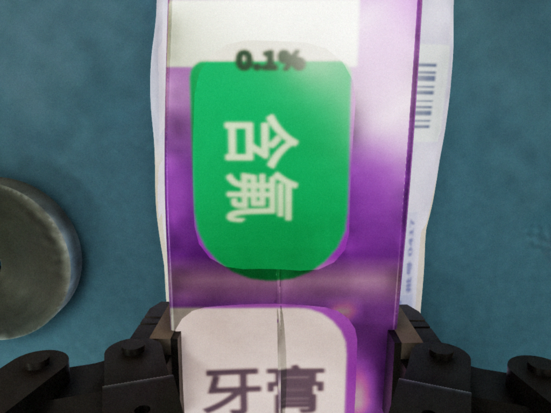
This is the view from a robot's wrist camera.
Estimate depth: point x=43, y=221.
approximately 25.8 cm

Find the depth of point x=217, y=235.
approximately 11.4 cm

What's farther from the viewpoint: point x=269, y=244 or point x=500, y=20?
point x=500, y=20

